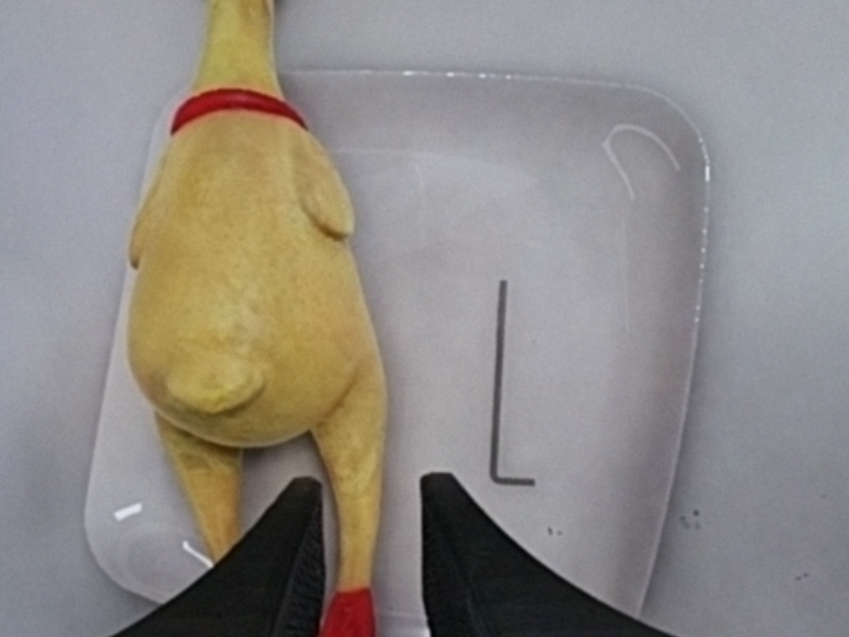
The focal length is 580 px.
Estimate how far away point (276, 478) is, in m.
0.253
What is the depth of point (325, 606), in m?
0.240
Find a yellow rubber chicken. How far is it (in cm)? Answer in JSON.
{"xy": [217, 318], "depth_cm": 17.2}
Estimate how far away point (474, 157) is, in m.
0.236
